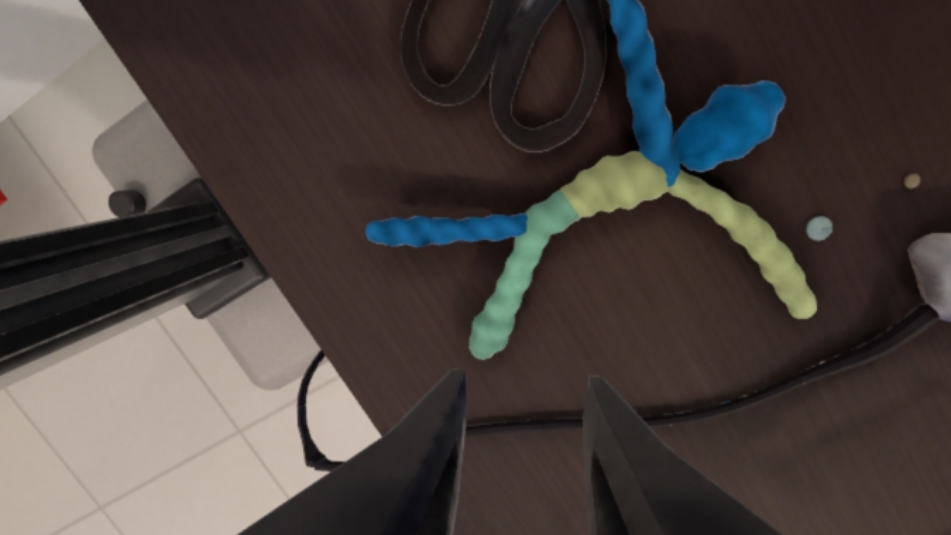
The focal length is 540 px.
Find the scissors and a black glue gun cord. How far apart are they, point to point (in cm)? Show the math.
Scissors: at (508, 17), depth: about 17.0 cm
Black glue gun cord: at (834, 366), depth: about 18.7 cm
Offset in the image plane: about 16.0 cm
Depth offset = 18.7 - 17.0 = 1.7 cm
Straight-line distance = sqrt(offset in the image plane^2 + depth offset^2) = sqrt(16.0^2 + 1.7^2) = 16.1 cm
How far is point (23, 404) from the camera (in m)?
1.140
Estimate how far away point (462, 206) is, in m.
0.193
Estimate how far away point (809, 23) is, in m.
0.168
